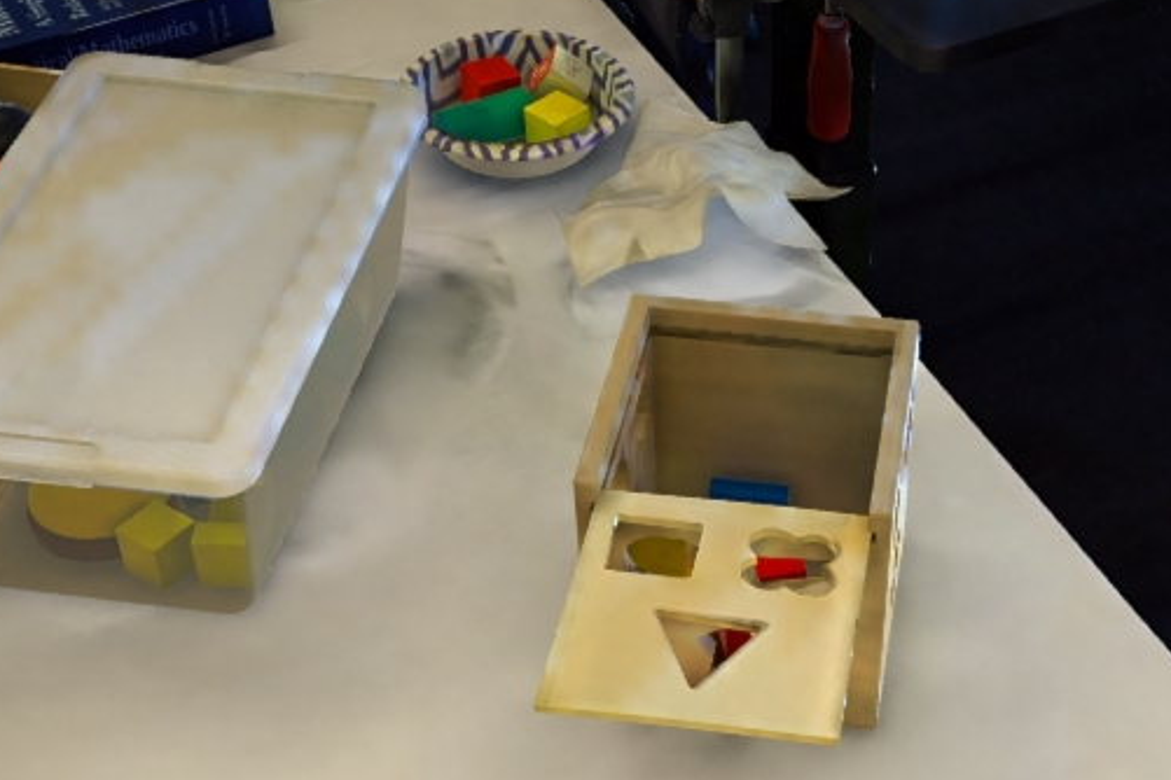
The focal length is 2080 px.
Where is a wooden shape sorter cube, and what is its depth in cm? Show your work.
Position in the image: (835, 447)
Edges: (575, 499), (904, 536)
Size in pixels = √((904 − 575)² + (536 − 499)²) = 331 px
Real size ≈ 16.0 cm
Depth = focal length × real size / size in pixels = 2080 × 16.0 / 331 = 100.5 cm
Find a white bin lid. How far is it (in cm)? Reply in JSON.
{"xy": [26, 332], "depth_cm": 101.9}
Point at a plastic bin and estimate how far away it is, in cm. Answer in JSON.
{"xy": [171, 549], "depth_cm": 100.5}
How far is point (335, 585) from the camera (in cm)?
106.8
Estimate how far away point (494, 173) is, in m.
1.31
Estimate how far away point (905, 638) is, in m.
1.06
